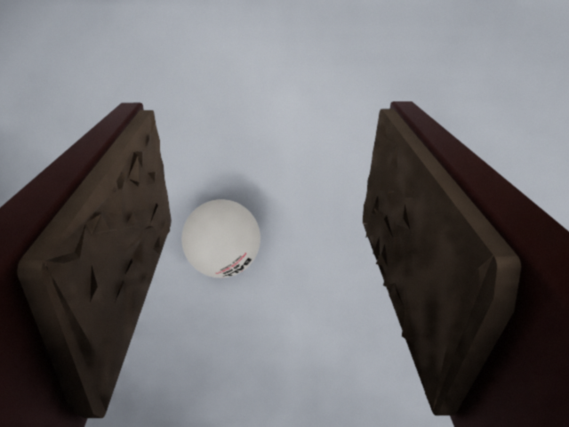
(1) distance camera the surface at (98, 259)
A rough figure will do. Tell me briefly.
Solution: Around 4 cm.
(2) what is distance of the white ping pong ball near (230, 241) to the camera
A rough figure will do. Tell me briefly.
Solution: Maybe 18 cm.
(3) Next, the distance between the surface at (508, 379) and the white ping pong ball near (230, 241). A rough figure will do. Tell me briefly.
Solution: ~16 cm
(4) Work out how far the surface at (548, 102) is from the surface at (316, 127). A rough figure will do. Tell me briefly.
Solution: That's roughly 12 cm.
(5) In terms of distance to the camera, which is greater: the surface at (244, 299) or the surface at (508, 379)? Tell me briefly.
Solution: Looks like the surface at (244, 299).
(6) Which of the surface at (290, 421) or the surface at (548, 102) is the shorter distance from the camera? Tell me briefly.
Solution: I'd say the surface at (548, 102).
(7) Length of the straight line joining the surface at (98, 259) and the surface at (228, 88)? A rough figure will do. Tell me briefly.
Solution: About 17 cm.
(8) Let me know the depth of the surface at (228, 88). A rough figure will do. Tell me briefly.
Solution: It's 20 cm away.
